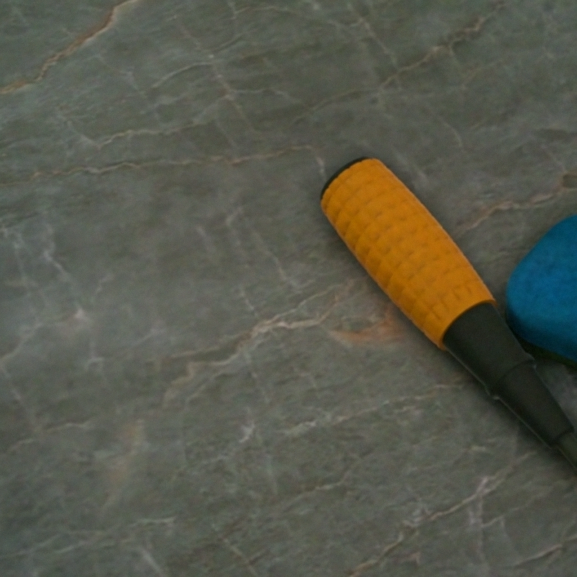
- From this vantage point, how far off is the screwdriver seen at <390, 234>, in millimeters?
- About 566 millimeters.
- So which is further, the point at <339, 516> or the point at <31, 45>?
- The point at <31, 45>.
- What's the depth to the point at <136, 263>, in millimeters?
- About 592 millimeters.
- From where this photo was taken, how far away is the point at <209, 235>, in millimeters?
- About 595 millimeters.
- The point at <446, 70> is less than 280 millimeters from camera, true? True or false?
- False.
